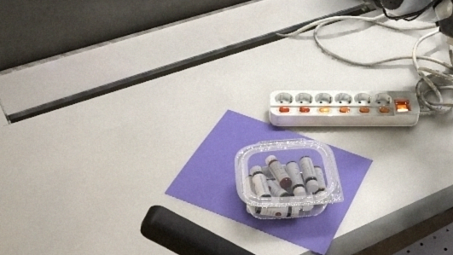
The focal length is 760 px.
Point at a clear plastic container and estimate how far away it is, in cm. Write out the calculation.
Position in the image: (297, 179)
Opposite edges: (236, 183), (338, 173)
Span in pixels = √((338 − 236)² + (183 − 173)²) = 102 px
Physical span ≈ 19.0 cm
Distance from the camera = focal length × physical span ÷ span in pixels = 760 × 19.0 ÷ 102 = 141.6 cm
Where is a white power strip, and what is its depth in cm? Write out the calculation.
Position in the image: (354, 115)
Opposite edges: (268, 108), (426, 108)
Span in pixels = 426 − 268 = 158 px
Physical span ≈ 34.3 cm
Distance from the camera = focal length × physical span ÷ span in pixels = 760 × 34.3 ÷ 158 = 165.0 cm
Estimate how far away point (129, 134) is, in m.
1.544
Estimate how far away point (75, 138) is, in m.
1.525
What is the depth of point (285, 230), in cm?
138.0
